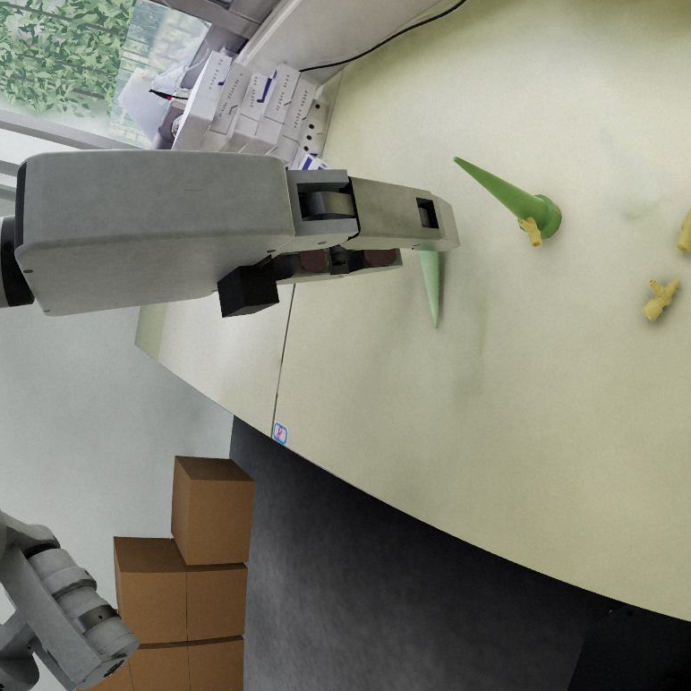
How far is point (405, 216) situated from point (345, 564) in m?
1.644

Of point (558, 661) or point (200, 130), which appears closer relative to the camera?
point (200, 130)

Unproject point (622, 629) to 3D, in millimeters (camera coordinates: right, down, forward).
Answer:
(463, 509, 499)

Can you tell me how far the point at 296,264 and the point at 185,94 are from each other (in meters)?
0.752

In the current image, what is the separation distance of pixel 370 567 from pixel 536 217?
4.961 feet

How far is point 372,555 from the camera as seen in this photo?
56.71 inches

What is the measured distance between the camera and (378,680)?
50.74 inches

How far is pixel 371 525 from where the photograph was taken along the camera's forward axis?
1.475 m

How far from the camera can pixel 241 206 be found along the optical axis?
6.63 inches

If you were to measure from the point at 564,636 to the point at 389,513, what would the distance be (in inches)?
29.26

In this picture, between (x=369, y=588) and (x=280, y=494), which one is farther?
(x=280, y=494)

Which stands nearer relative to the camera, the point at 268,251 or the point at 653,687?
the point at 268,251

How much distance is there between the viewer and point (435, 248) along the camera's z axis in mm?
303

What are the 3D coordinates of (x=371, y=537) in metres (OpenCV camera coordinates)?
(0.084, 0.721, 1.465)

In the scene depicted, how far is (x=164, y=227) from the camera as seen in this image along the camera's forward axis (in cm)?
14.9

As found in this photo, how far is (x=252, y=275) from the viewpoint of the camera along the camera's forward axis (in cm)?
23.1

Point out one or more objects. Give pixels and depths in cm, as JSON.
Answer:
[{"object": "green cone", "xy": [433, 288], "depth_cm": 33.9}]

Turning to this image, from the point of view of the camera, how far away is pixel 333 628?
1564 mm
